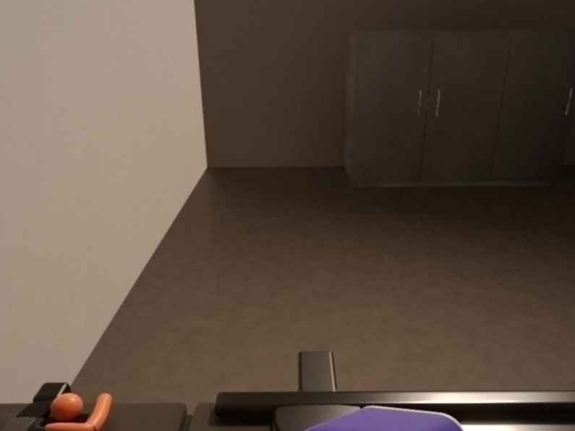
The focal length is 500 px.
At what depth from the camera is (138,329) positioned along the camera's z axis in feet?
5.155

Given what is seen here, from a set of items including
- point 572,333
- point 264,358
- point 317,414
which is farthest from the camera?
point 572,333

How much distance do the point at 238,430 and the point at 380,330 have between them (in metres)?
1.401

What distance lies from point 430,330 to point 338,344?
303mm

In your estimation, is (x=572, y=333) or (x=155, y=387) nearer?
(x=155, y=387)

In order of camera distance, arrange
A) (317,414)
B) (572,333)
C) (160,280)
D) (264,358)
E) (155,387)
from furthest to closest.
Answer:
(160,280) > (572,333) > (264,358) > (155,387) > (317,414)

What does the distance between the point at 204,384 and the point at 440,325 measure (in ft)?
2.496

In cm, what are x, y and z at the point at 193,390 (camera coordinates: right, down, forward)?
(-24.8, 46.4, 129.9)

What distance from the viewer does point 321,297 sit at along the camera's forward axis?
1.739 m

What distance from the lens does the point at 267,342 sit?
1494 mm

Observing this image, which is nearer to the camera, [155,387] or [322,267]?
[155,387]

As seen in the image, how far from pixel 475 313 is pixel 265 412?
5.147 ft

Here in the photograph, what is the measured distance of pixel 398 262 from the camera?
1.994m

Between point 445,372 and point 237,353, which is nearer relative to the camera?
point 445,372

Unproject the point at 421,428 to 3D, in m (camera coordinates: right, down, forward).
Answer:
(0.041, 0.065, 0.148)

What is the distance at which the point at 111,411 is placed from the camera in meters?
0.218

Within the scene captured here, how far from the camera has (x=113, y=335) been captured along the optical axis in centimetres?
154.0

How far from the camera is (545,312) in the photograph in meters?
1.628

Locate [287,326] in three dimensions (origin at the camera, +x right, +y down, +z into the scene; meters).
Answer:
(0.000, 0.357, 1.573)

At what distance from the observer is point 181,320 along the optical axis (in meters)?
1.614

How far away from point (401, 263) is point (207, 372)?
94.9 cm

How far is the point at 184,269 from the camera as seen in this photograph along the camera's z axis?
196.2cm

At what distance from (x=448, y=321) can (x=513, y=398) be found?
57.48 inches
